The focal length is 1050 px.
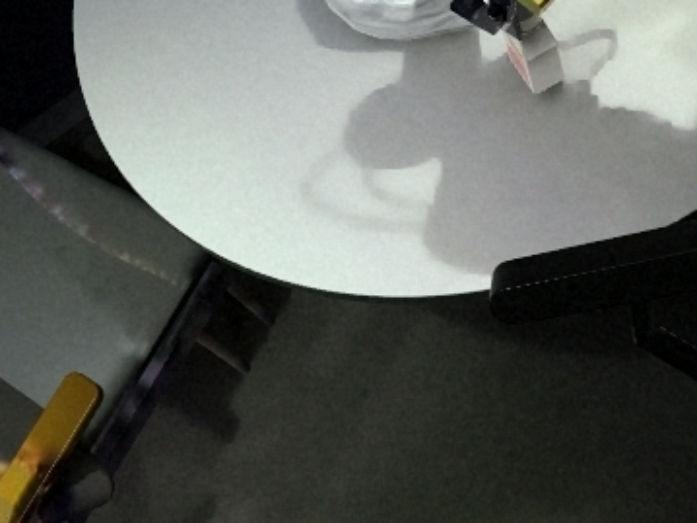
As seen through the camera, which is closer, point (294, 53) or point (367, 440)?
point (294, 53)

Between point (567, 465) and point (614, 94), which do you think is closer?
point (614, 94)

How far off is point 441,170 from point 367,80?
0.498 ft

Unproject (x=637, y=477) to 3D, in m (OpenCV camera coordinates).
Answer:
(0.443, 0.333, 1.703)

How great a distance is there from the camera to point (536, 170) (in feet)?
3.744

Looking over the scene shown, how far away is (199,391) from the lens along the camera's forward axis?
77.13 inches

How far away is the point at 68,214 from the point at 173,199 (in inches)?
20.60

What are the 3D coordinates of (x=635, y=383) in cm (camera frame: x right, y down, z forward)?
(45.3, 19.5, 175.3)

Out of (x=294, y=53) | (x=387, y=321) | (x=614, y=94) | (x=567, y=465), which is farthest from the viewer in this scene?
(x=387, y=321)

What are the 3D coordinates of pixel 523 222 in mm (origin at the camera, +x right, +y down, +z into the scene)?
(179, -41, 1125)

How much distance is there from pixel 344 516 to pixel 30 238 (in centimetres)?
71.2

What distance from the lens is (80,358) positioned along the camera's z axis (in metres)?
1.612

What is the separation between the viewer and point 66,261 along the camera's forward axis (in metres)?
1.683

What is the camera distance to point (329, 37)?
127.6cm

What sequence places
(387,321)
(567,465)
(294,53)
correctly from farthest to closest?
(387,321), (567,465), (294,53)

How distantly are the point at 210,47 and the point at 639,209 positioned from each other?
56.1 cm

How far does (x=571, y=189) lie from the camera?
1.123 meters

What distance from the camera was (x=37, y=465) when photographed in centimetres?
141.0

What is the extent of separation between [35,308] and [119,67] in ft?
1.649

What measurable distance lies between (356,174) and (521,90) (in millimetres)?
201

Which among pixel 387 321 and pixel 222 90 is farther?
pixel 387 321

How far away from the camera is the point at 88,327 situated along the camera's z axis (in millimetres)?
1628

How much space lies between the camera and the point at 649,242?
665 millimetres
